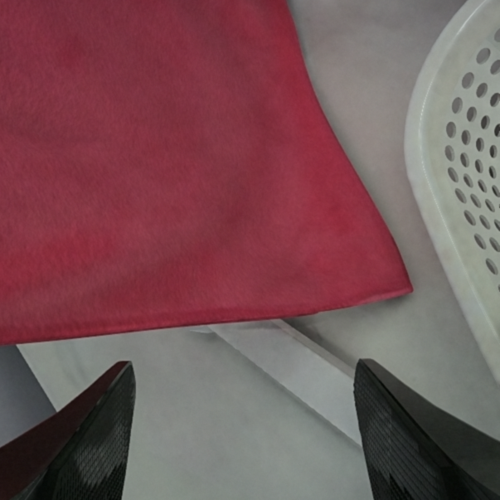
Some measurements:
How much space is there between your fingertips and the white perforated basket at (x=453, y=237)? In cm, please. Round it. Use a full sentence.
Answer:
The gap from the gripper tips to the white perforated basket at (x=453, y=237) is around 14 centimetres.
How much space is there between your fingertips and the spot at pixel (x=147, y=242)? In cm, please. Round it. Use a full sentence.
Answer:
The gap from the gripper tips to the spot at pixel (x=147, y=242) is around 12 centimetres.
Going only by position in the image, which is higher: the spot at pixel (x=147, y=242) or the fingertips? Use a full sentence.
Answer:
The spot at pixel (x=147, y=242) is higher in the image.
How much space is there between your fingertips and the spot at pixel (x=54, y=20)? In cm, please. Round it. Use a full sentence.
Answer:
The gap from the gripper tips to the spot at pixel (x=54, y=20) is around 20 centimetres.
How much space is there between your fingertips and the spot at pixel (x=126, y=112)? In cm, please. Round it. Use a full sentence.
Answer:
The gap from the gripper tips to the spot at pixel (x=126, y=112) is around 18 centimetres.
